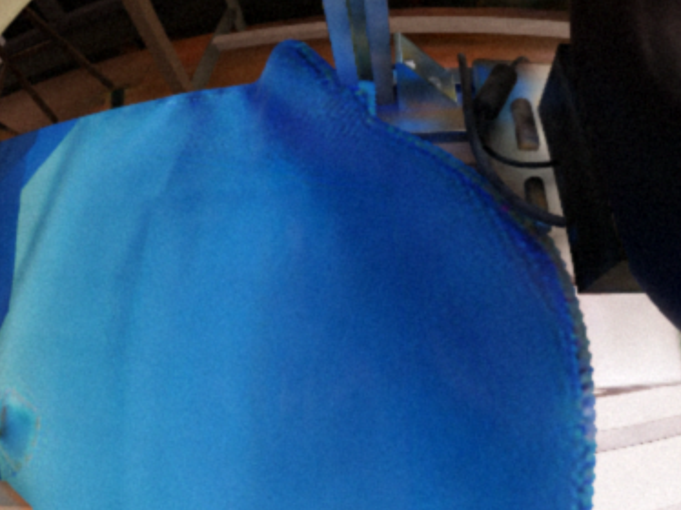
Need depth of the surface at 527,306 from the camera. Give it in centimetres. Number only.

15.6

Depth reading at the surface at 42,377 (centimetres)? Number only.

19.1

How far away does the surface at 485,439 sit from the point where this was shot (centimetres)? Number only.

14.0

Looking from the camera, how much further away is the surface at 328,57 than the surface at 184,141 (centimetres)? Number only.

112.5

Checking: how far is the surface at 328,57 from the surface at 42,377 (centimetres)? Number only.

140.3

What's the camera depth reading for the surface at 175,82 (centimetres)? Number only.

111.5

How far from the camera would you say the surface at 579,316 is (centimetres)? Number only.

15.0

